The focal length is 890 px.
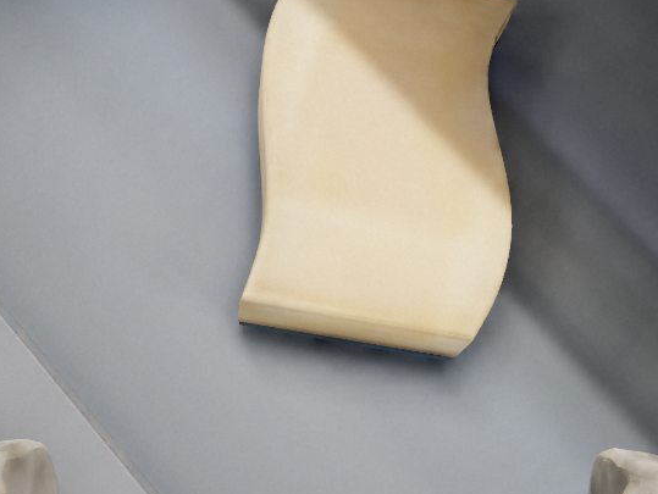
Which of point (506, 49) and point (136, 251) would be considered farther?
point (506, 49)

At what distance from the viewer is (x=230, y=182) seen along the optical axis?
0.939 feet

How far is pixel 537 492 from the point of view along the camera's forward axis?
26.2 centimetres

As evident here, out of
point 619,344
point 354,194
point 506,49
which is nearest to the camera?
point 354,194

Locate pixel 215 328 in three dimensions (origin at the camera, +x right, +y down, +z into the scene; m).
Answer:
(-0.034, 0.025, 0.270)

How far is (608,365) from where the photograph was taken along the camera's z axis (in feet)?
0.911

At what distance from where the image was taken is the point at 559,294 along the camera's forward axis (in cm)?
28.4

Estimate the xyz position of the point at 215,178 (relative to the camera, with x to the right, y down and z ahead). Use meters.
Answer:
(-0.036, -0.022, 0.286)

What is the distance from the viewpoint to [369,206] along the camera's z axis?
0.257m

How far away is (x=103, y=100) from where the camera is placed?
0.292 m

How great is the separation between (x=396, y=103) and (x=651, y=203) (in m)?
0.098

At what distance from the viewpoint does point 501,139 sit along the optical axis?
11.84 inches

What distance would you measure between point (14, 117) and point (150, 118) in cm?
4.2

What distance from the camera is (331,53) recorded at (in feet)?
0.897

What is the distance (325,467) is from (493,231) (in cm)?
8.5

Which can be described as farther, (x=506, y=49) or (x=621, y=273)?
(x=506, y=49)

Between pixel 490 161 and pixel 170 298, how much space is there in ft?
0.344

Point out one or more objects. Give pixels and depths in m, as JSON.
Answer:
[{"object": "yellow sponge", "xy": [392, 128], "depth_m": 0.266}]
